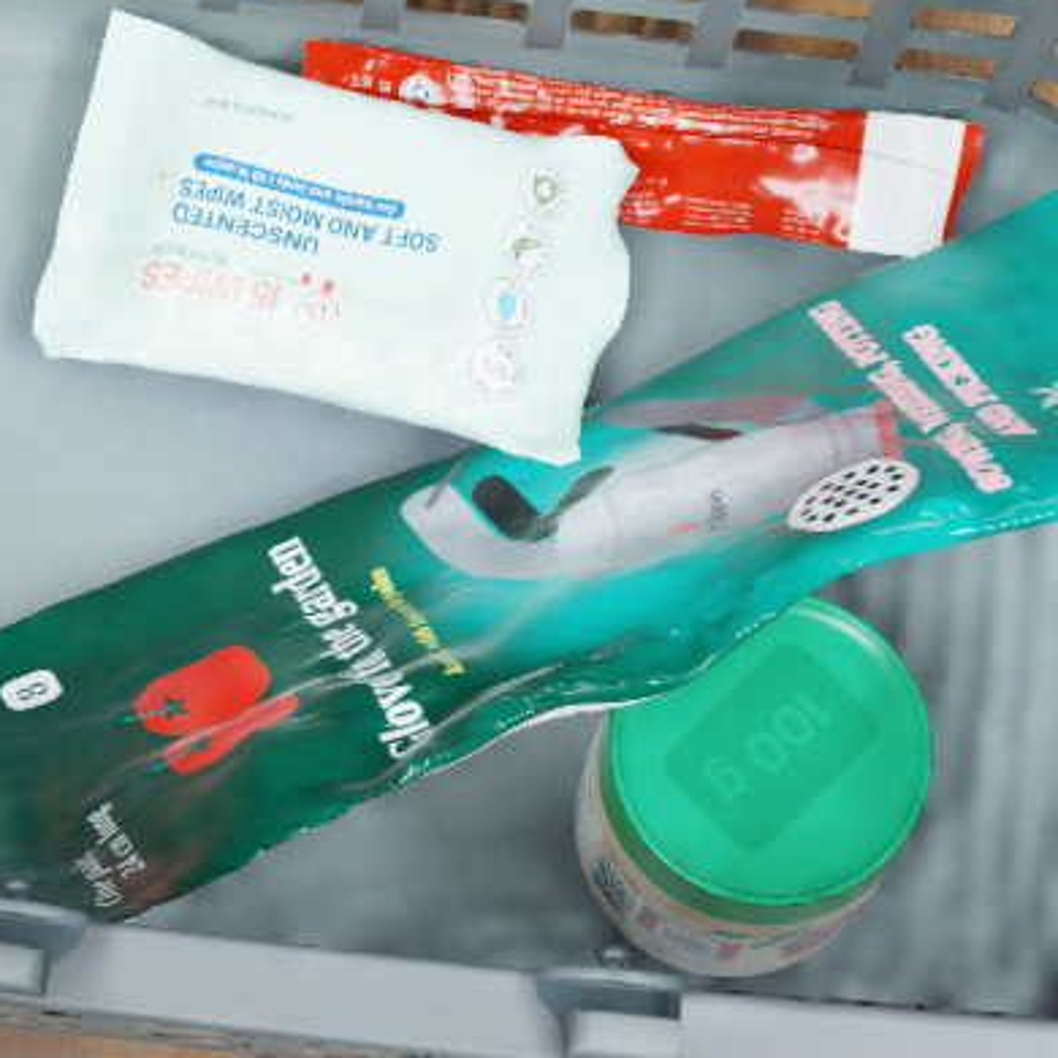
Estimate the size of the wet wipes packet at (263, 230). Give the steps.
True size ≈ 12.4 cm
Endpoints: (68, 180), (621, 322)
Size in pixels = √((621 - 68)² + (322 - 180)²) = 571 px
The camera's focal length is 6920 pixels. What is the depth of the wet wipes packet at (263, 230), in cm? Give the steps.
Distance from the camera = focal length · true size / size in pixels = 6920 · 12.4 / 571 = 150.3 cm
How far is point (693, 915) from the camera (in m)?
1.425
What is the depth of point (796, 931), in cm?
142.9
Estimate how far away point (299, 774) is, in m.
1.391
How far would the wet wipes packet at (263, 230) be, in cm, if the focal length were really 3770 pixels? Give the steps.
Distance from the camera = focal length · true size / size in pixels = 3770 · 12.4 / 571 = 81.9 cm
